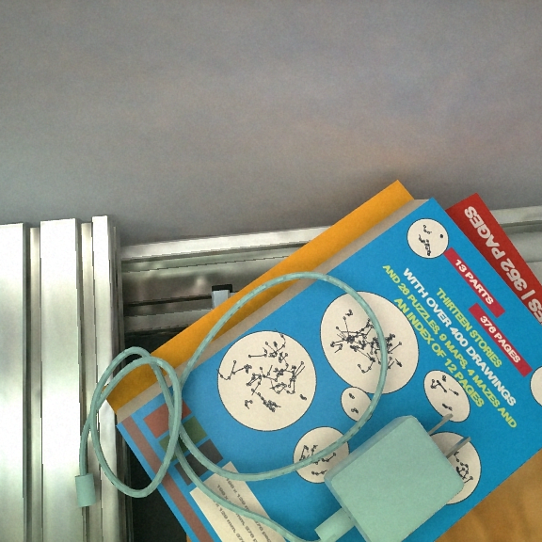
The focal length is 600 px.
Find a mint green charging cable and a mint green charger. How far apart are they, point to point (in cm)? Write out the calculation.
Mint green charging cable: pixel (329, 528), depth: about 25.7 cm
Mint green charger: pixel (381, 491), depth: about 25.1 cm
Difference in the image plane: about 2.8 cm
Depth difference = 25.7 - 25.1 = 0.6 cm
Straight-line distance = sqrt(difference in the image plane^2 + depth difference^2) = sqrt(2.8^2 + 0.6^2) = 2.9 cm
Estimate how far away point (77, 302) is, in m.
0.341
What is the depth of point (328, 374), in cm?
29.0
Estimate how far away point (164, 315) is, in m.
0.386
